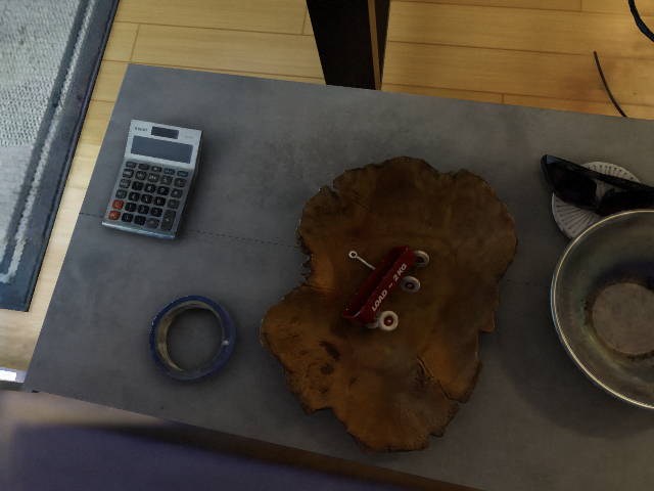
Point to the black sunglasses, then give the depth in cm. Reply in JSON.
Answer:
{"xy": [555, 171], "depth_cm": 64.8}

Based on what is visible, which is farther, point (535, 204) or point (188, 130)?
point (188, 130)

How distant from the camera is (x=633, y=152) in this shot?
0.671 meters

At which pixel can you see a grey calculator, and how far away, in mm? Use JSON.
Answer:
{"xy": [154, 175], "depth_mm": 721}

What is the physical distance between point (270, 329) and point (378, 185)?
20.1cm

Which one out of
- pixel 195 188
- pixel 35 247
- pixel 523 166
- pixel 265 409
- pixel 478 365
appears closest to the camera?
pixel 478 365

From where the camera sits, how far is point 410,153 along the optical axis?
70.6cm

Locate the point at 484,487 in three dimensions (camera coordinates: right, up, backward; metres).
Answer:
(0.162, -0.247, -0.589)

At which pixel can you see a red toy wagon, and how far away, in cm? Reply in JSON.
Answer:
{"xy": [373, 286], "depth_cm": 63.8}

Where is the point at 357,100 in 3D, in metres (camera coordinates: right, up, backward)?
(0.039, 0.185, -0.736)

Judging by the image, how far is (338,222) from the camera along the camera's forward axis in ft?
2.144

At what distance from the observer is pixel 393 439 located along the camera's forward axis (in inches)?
22.54

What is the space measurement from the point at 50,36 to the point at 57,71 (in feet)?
0.439

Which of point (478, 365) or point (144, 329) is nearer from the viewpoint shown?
point (478, 365)

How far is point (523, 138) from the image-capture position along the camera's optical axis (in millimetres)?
693

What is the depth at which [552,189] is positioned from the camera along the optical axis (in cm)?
65.9

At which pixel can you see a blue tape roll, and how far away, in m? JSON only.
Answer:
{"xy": [204, 303], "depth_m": 0.657}

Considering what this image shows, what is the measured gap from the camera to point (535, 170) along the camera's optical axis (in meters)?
0.680

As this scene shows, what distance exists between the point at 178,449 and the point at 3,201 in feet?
4.345

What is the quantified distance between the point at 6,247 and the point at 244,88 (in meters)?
1.152

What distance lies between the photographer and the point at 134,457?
0.481 m
